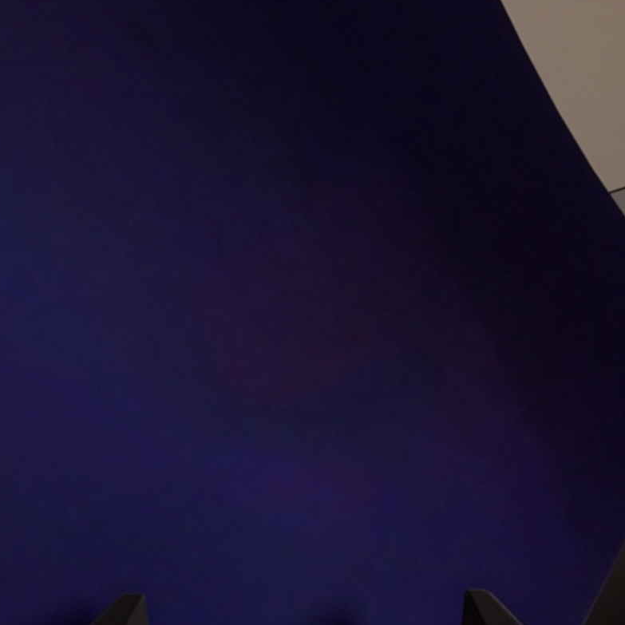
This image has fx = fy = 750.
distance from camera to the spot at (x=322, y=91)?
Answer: Approximately 13.5 cm.
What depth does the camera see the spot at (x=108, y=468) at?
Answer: Approximately 12.5 cm.
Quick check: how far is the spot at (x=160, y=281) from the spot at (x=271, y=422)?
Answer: Approximately 3.0 cm.
